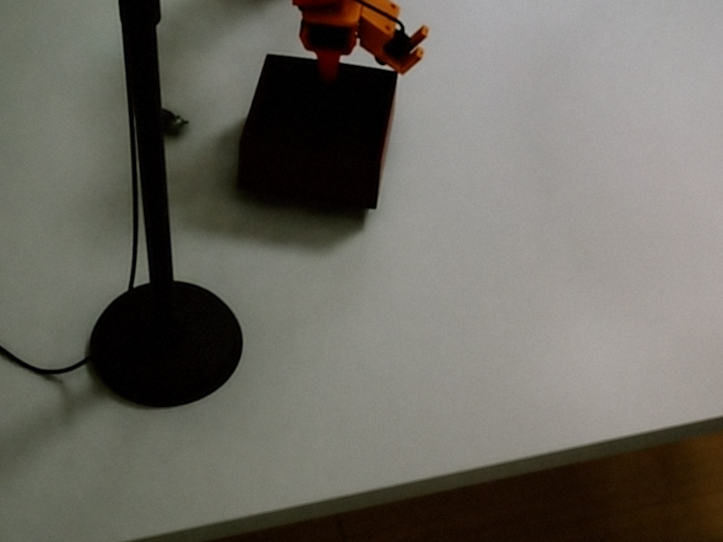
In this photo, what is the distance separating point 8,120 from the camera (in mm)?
1230

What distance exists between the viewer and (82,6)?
1336 millimetres

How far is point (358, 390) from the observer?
106.6 centimetres

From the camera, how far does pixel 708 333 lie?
112.3 centimetres

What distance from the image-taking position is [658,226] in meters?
1.196

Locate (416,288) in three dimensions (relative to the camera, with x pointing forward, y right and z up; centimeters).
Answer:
(113.5, 4.6, -1.4)

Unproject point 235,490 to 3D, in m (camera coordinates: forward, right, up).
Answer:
(1.003, -0.092, -0.160)

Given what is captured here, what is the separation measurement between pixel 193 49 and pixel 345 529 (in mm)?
769

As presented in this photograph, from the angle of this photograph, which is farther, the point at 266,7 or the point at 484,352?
the point at 266,7

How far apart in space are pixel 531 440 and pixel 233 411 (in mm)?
228

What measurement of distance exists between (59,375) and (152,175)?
0.719 feet

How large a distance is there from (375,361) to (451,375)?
0.061 meters

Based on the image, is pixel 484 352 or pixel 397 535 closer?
pixel 484 352

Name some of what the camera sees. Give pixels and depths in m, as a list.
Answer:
- dark red box [352,129]: 1.222 m

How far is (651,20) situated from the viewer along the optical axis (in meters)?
1.373

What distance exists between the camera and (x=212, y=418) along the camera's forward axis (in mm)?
1042

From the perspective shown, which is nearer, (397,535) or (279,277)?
(279,277)

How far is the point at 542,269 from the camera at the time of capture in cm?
115.6
